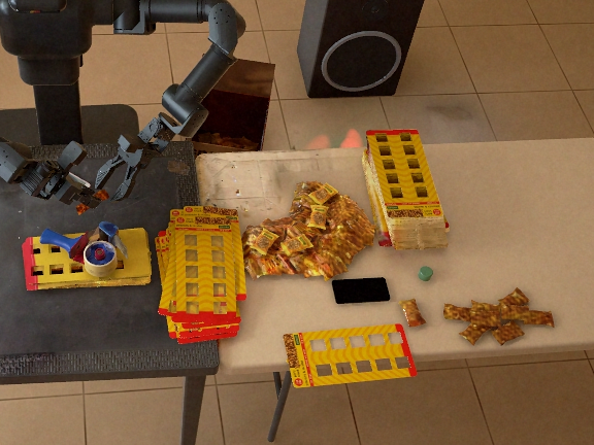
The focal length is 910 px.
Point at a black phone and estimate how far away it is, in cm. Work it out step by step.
Location: (354, 289)
Opposite edges: (333, 292), (387, 289)
Apparent span = √((387 − 333)² + (292 − 289)²) = 54 px
Physical span ≈ 15.6 cm
Distance = focal length × physical span / apparent span = 910 × 15.6 / 54 = 262.9 cm
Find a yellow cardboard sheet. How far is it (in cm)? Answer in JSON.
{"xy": [140, 264], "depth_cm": 252.0}
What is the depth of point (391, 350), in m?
2.452
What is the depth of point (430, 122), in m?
4.024
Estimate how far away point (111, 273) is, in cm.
249.8
